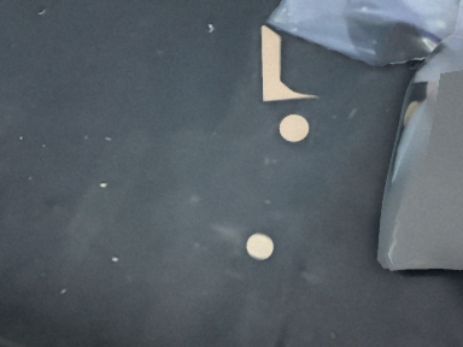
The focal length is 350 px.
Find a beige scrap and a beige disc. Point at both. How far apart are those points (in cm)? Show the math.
Beige scrap: pixel (271, 41), depth ≈ 22.9 cm
Beige disc: pixel (298, 127), depth ≈ 21.0 cm
Gap in the image plane ≈ 6.1 cm
Depth gap = 22.9 - 21.0 = 1.9 cm
Distance = √(gap in the image plane² + depth gap²) = √(6.1² + 1.9²) = 6.4 cm
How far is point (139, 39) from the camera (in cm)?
24.7
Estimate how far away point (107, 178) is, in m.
0.220
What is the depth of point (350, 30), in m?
0.215
